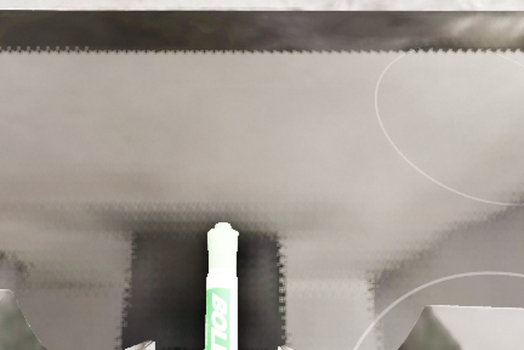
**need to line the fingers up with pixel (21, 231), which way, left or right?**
left

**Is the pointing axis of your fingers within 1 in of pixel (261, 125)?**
no

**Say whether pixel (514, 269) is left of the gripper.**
no

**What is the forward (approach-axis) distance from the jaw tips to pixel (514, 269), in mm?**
69 mm

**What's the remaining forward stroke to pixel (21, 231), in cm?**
8.1 cm

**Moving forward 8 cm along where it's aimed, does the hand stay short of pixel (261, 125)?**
yes

